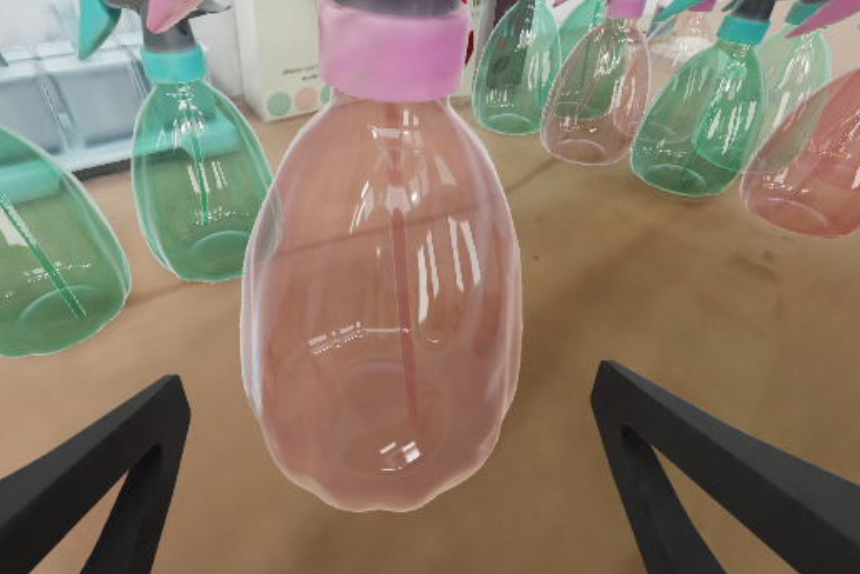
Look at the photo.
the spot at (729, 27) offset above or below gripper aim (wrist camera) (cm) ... 5.7 up
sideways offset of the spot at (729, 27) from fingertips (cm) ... 25.7 right
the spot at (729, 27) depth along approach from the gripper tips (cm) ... 28.7
